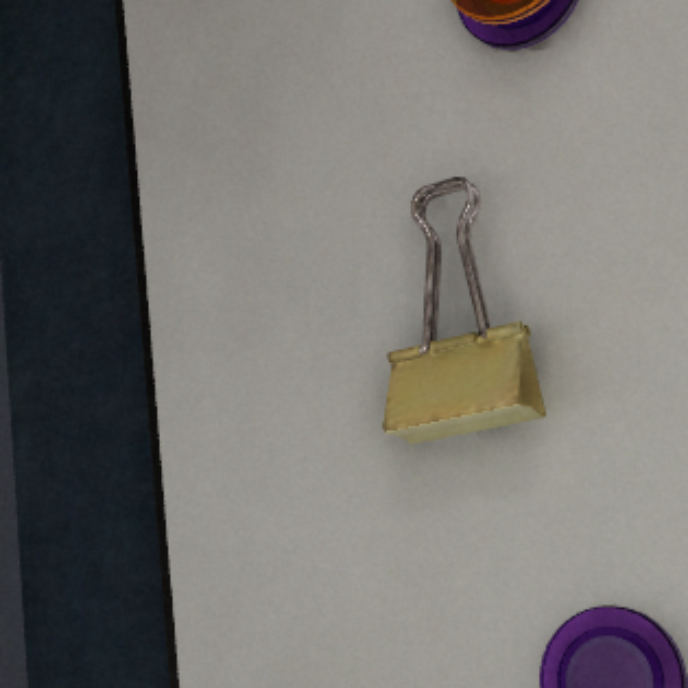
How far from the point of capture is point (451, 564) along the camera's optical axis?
12.20 inches

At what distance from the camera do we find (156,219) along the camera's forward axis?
0.367 metres

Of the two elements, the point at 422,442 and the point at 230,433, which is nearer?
the point at 422,442

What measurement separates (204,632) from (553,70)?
0.152 meters

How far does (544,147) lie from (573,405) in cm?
5.7

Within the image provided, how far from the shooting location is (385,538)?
31.9 cm

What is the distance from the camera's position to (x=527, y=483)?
304 mm

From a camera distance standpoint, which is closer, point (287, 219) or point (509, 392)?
point (509, 392)

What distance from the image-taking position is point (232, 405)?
1.136 ft

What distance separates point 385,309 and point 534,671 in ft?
0.289

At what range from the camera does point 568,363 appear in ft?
0.996

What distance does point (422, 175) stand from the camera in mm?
329

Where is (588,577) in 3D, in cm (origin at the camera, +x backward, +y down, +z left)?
(-29.4, 4.8, -5.0)

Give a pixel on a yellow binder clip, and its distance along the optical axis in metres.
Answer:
(459, 400), 0.301 metres

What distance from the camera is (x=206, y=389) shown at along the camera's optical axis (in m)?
0.351

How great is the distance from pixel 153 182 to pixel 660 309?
13.9cm

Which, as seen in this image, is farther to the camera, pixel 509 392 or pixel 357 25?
pixel 357 25

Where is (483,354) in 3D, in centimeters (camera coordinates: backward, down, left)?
(-30.5, 0.2, -3.0)
